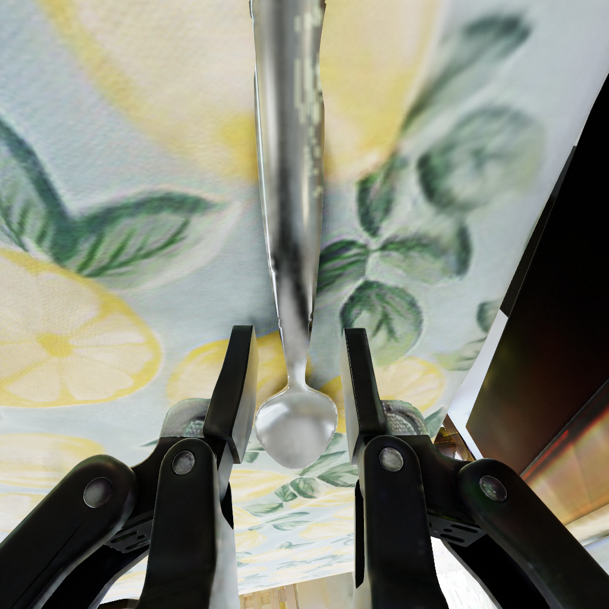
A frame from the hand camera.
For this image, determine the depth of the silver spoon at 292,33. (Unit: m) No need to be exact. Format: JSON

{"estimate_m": 0.06}

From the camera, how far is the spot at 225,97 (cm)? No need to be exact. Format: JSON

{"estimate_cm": 6}

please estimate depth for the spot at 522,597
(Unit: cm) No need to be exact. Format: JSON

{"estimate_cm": 6}

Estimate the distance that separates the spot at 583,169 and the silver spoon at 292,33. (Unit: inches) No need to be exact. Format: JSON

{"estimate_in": 6}

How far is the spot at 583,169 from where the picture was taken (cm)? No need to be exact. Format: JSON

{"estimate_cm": 13}

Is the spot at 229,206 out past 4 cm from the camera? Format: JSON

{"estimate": true}

